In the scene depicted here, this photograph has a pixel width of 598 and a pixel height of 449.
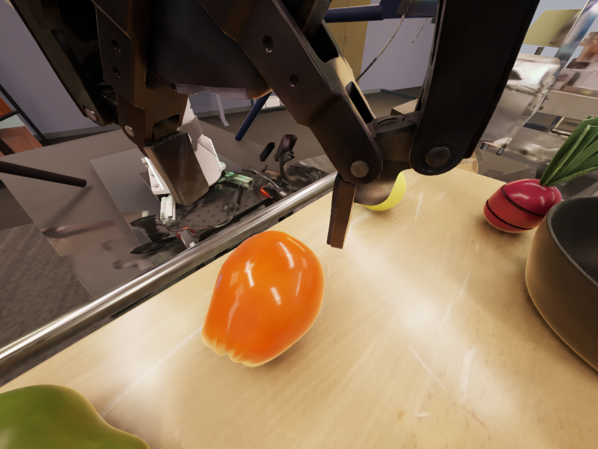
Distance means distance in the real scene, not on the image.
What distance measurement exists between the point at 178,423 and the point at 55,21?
0.658 feet

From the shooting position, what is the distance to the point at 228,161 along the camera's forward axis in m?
0.691

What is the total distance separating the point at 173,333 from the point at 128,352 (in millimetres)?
32

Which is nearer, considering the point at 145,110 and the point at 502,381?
the point at 145,110

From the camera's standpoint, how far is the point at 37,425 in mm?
89

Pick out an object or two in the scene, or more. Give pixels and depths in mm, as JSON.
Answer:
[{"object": "red radish toy", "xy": [522, 192], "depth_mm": 208}, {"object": "orange-red toy apple", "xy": [282, 309], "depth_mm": 113}]

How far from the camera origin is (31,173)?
1.616ft

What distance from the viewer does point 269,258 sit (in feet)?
0.399

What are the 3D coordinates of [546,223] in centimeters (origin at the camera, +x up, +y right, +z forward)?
(0.1, 18.4, 15.5)

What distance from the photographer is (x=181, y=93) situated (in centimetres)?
7.1

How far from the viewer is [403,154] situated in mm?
62

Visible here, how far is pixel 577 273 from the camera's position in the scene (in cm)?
12.5

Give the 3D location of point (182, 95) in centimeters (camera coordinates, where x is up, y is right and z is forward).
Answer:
(5.8, -5.3, 9.2)

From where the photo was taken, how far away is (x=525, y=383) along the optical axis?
5.41 inches

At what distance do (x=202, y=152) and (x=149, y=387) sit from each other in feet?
1.443

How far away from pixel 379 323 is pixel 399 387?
0.136 feet

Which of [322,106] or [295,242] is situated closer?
[322,106]

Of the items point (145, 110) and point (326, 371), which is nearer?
point (145, 110)
